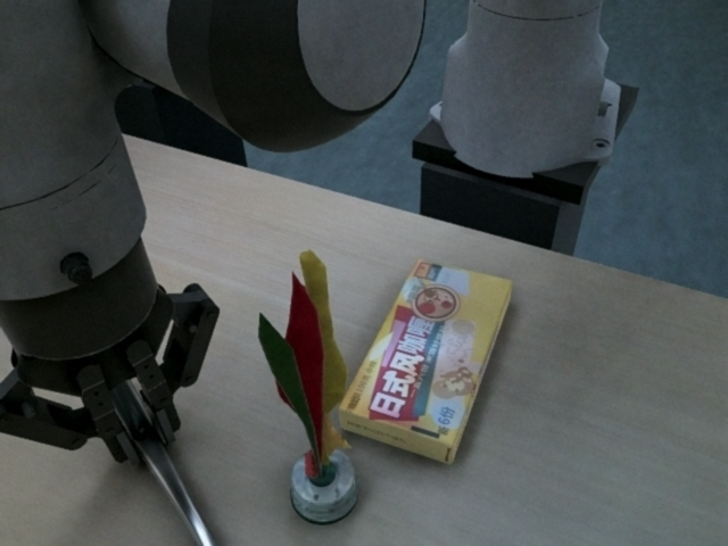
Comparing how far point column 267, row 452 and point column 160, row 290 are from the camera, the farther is point column 267, row 452.
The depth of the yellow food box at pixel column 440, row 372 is 17.1 inches.
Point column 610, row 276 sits 20.8 inches from the camera.
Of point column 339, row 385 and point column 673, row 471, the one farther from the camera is point column 673, row 471.
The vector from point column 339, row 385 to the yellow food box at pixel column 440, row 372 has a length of 4.6 inches.
